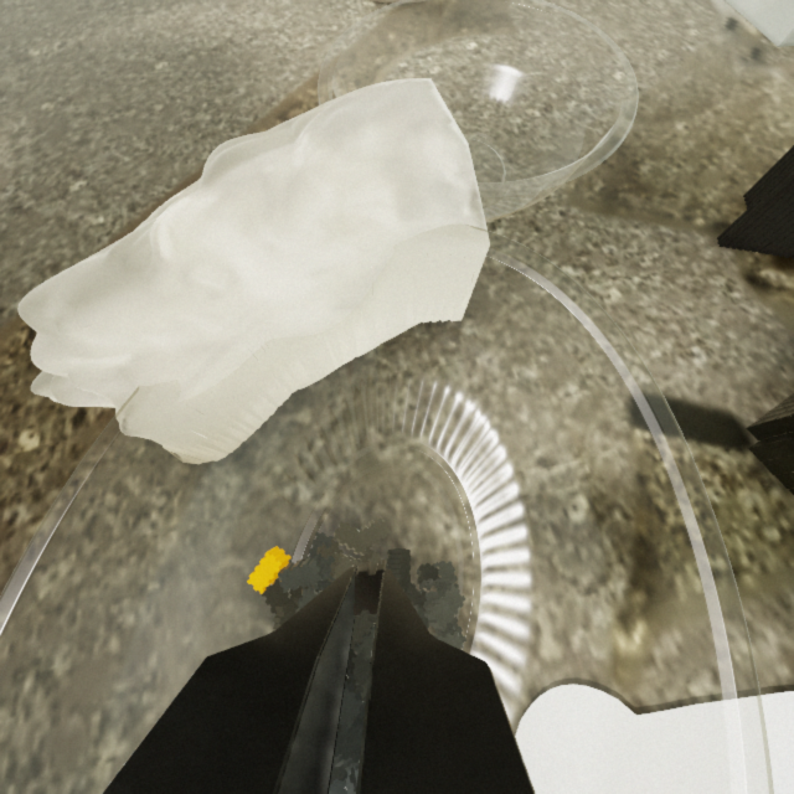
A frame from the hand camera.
I'm aiming for the crumpled bag at pixel (289, 192): left or right from here?
left

How far should the end effector advance along its axis to be level with the crumpled bag at pixel (289, 192) (centimetres)?
1.0 cm

wrist camera: gripper needs up or down to point at the crumpled bag at pixel (289, 192)?
up

